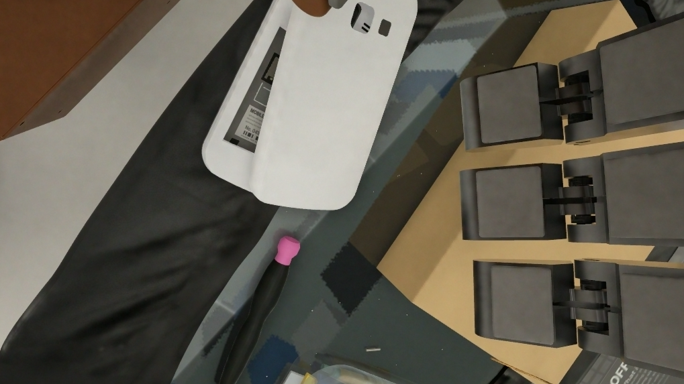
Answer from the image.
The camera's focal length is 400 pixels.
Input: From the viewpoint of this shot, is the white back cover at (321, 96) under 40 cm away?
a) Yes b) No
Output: a
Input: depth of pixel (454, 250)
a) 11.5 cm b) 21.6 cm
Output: b
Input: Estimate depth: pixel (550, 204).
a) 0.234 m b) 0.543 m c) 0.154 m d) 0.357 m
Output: c
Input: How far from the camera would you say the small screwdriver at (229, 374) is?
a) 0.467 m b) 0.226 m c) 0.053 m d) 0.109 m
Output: b
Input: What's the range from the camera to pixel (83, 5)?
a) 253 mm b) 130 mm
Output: a
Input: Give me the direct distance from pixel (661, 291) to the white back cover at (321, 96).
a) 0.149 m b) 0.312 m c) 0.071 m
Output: a
